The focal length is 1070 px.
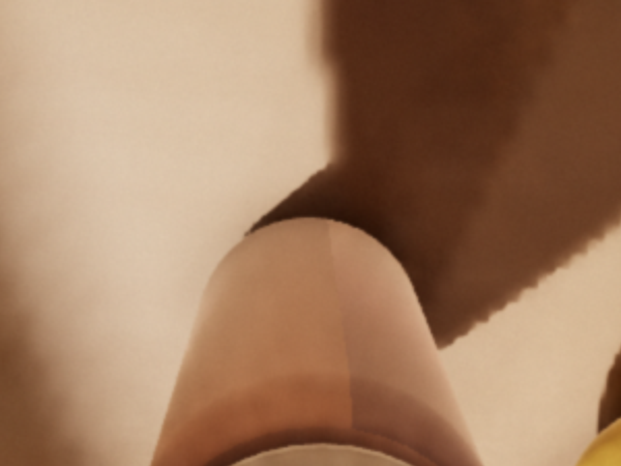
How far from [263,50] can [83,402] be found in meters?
0.075

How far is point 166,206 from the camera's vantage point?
196 millimetres

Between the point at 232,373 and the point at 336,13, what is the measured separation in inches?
3.45

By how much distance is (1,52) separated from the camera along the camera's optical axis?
0.189m

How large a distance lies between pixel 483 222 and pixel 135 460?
0.081m

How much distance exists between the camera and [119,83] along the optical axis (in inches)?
7.50

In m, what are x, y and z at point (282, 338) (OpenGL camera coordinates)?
(-0.003, -0.013, -0.127)

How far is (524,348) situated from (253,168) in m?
0.062

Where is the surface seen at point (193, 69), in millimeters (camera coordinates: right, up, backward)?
(-21, 29, -190)

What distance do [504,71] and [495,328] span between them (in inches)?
1.89

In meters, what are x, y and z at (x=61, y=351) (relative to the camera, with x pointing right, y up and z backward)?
(-0.047, -0.022, -0.202)

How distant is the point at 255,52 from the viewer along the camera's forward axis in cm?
19.0

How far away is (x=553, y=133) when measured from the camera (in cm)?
19.4

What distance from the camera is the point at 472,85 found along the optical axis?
0.192 m

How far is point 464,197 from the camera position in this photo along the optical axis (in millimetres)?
196

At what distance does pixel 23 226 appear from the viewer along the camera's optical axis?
19.6 centimetres

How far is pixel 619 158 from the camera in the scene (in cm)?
19.5
